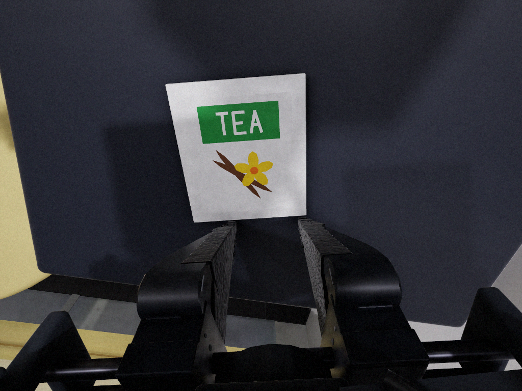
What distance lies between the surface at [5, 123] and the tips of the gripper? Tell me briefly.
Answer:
42.3 cm in a straight line.
